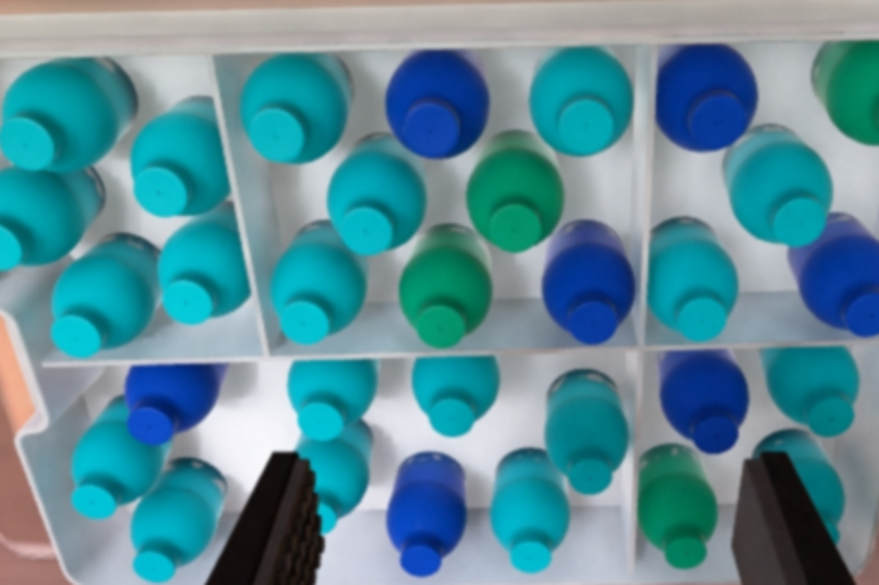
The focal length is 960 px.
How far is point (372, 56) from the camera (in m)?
0.25
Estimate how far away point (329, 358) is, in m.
0.26
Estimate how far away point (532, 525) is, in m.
0.29
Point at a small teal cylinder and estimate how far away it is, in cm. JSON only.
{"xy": [375, 202], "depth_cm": 23.2}
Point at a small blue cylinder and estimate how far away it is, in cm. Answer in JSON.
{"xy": [451, 106], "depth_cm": 22.0}
